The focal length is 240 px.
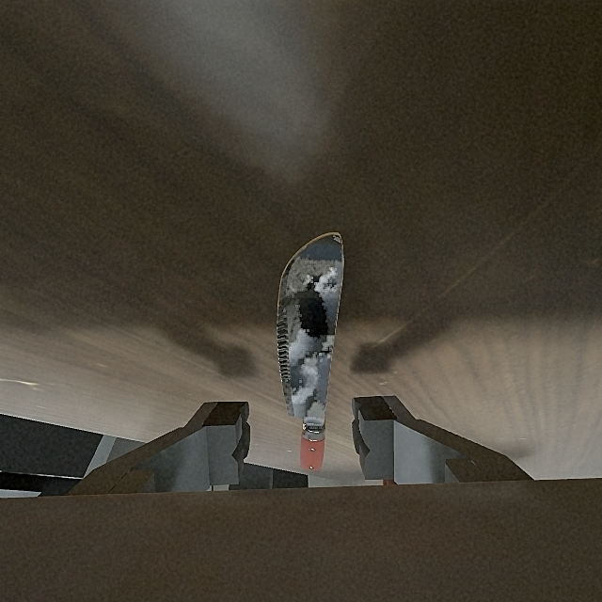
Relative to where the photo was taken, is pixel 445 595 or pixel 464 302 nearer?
pixel 445 595

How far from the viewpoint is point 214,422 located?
0.229ft

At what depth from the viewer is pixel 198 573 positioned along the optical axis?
0.084ft

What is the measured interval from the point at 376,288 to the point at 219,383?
7.7cm

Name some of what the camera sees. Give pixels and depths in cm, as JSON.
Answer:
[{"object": "knife", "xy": [309, 284], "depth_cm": 5.8}]

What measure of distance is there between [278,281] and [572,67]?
57 mm

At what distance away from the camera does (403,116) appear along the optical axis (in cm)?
3.6

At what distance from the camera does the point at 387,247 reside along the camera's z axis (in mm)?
54

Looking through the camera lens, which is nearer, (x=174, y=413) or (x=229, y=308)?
(x=229, y=308)

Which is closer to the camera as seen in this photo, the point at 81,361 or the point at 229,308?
the point at 229,308

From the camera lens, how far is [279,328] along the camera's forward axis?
7.2 cm

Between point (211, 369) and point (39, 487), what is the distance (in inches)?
14.70

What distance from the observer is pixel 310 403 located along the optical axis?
10.9 cm

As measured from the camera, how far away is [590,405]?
13.2cm

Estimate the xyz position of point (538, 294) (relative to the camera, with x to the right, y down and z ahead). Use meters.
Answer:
(0.064, -0.002, 0.066)

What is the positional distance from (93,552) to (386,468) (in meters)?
0.066

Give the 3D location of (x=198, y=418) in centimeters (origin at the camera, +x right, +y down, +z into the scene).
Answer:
(-3.0, 3.5, 7.2)

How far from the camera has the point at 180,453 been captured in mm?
61
